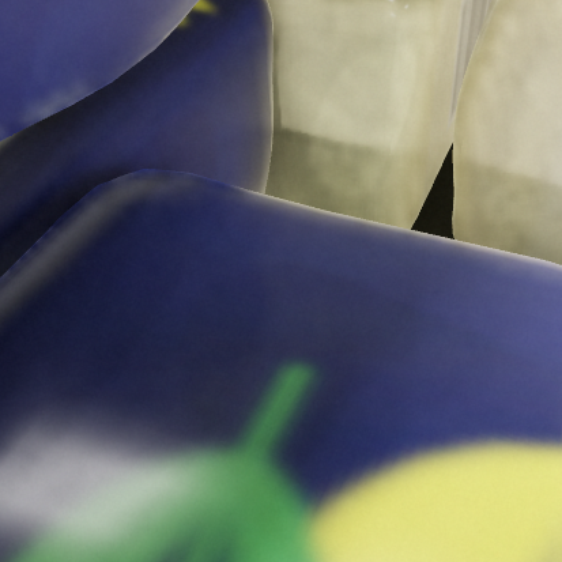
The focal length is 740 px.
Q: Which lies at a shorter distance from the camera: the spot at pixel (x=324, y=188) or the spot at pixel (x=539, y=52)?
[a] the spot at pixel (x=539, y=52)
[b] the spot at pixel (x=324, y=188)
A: a
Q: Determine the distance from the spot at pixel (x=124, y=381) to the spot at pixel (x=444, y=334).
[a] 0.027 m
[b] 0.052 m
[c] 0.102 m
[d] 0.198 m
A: a
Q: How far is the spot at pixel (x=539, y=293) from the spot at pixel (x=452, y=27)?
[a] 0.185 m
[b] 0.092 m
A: b
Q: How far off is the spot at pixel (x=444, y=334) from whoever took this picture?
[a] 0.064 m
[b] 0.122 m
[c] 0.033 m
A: a
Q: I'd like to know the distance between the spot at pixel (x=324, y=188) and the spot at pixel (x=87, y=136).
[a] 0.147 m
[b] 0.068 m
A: b
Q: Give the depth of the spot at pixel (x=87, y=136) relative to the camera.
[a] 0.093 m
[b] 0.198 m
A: a
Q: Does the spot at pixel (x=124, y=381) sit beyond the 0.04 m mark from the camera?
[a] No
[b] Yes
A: b
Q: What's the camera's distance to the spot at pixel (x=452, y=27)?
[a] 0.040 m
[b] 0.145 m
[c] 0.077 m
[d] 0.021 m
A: b
